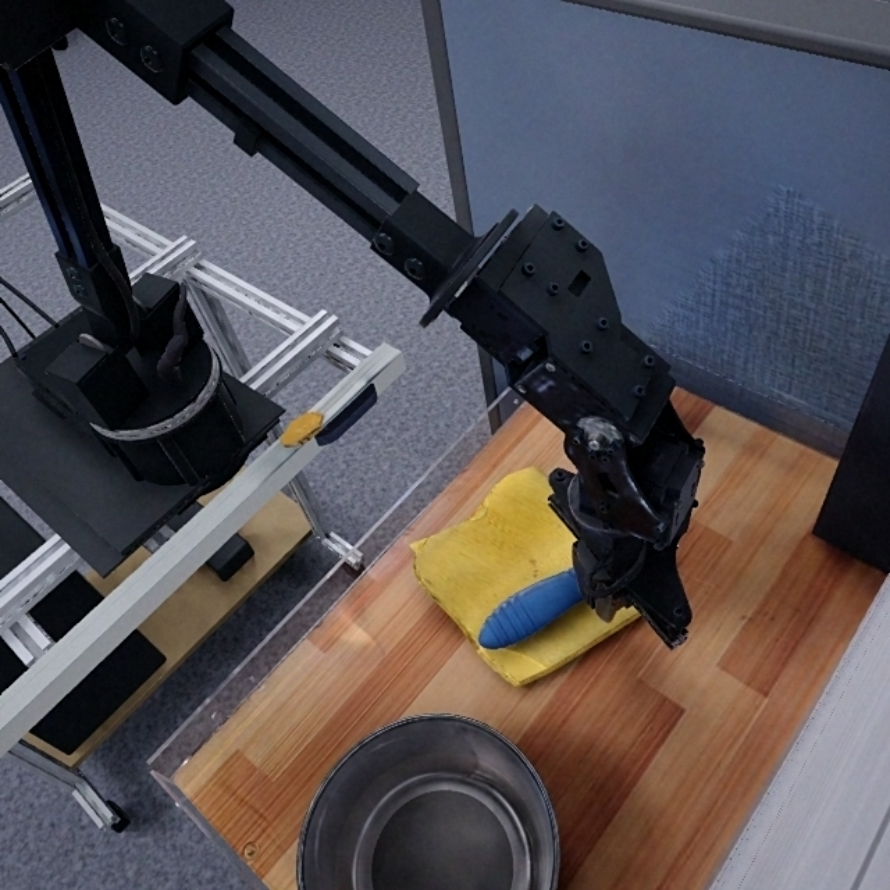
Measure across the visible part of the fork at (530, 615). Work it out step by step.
Actual span ≈ 2.4 cm
Edges: (518, 592), (538, 629)
Span in pixels = √((538 - 518)² + (629 - 592)²) = 42 px
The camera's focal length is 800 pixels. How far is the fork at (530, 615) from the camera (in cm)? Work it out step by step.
Distance from the camera = focal length · actual span / span in pixels = 800 · 2.4 / 42 = 45.7 cm
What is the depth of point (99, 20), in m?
0.273
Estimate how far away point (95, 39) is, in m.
0.281
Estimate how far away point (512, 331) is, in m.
0.289
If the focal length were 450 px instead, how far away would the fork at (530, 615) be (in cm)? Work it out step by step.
Distance from the camera = focal length · actual span / span in pixels = 450 · 2.4 / 42 = 25.7 cm
